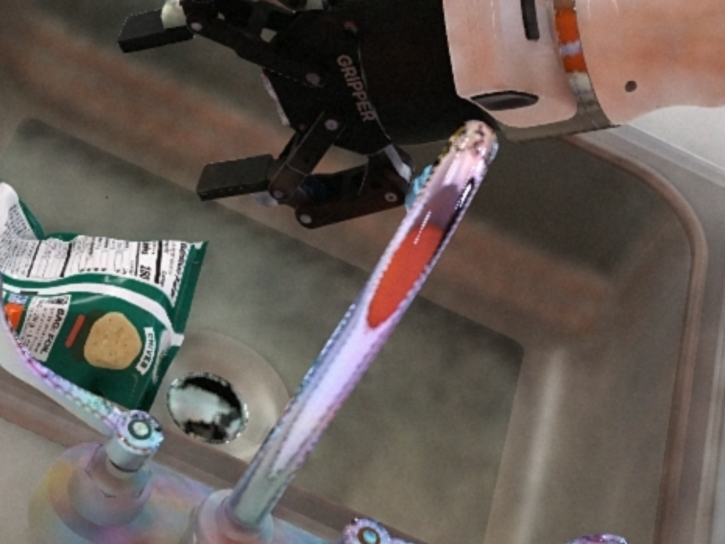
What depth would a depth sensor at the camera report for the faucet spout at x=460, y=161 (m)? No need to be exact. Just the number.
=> 0.68
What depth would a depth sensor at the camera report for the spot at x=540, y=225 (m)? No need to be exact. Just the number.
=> 1.15
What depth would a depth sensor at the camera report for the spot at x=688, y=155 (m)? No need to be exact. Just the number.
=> 1.13
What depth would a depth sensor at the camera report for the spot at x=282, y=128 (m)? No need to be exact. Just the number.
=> 1.13
